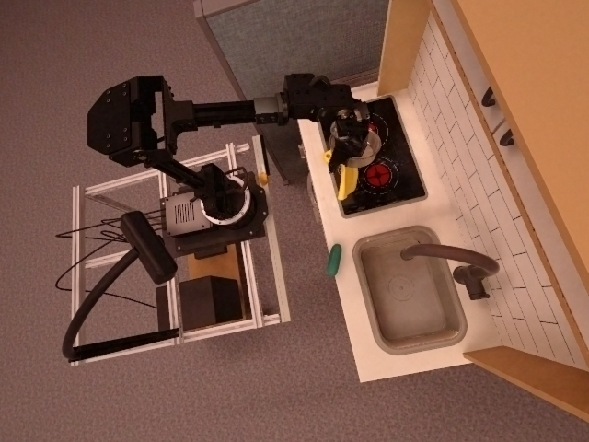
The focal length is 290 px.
The surface at (309, 39) lies at roughly 67.8 cm from the camera.
The yellow cloth at (352, 177) has a depth from the camera of 62.9 cm.
The surface at (5, 308) lies at roughly 149.9 cm from the camera.
Measured from the camera, the green rounded cylinder at (333, 261) is 62.2 cm away.
From the look of it, the surface at (311, 79) is 37.3 cm from the camera.
Of the surface at (176, 25) and the surface at (120, 197), the more distant from the viewpoint is the surface at (176, 25).
Looking at the surface at (214, 181) and the surface at (500, 392), the one further back is the surface at (500, 392).
